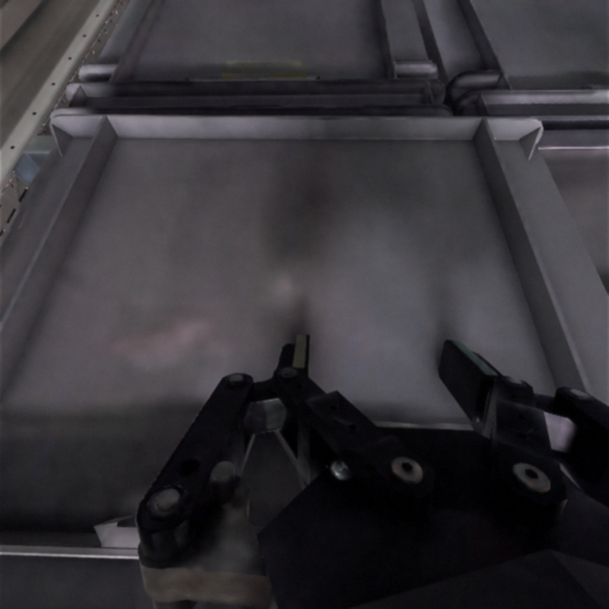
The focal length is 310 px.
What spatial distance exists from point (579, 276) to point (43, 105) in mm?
489

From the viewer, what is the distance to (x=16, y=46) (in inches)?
11.72

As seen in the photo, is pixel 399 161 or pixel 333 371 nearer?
pixel 333 371

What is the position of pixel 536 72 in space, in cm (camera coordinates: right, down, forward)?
(26.7, -26.7, 35.3)

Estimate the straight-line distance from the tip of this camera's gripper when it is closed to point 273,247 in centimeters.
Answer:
8.9

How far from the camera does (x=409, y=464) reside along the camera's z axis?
0.209ft

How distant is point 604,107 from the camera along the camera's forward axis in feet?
1.04

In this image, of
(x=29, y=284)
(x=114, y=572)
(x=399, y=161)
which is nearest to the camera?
(x=114, y=572)

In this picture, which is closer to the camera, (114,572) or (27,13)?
(114,572)

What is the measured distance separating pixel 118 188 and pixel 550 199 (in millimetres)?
308

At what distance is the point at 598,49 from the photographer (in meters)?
0.37

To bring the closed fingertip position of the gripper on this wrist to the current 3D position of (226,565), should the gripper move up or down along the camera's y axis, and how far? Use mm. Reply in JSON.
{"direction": "down", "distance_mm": 27}

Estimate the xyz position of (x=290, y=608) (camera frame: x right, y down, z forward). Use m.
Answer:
(-0.002, 0.051, 0.051)

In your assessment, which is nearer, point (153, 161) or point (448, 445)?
point (448, 445)

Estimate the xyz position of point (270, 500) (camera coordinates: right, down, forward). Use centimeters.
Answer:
(-1.5, 8.8, 13.6)

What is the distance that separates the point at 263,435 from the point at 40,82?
1.418ft

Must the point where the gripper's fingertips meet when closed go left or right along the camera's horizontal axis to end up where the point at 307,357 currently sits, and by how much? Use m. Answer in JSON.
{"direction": "left", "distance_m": 0.035}

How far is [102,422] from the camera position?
0.15m

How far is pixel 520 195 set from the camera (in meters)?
0.22

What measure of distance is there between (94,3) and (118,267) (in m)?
0.46

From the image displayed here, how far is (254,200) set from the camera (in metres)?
0.22

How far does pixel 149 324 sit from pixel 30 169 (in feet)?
0.81

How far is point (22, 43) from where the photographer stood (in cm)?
30.3

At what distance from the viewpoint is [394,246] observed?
19.8 cm

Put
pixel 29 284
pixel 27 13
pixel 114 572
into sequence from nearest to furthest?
1. pixel 114 572
2. pixel 29 284
3. pixel 27 13

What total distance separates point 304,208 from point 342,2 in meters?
0.40

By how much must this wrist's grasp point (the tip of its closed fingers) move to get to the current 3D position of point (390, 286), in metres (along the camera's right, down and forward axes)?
(0.015, -0.035, 0.019)
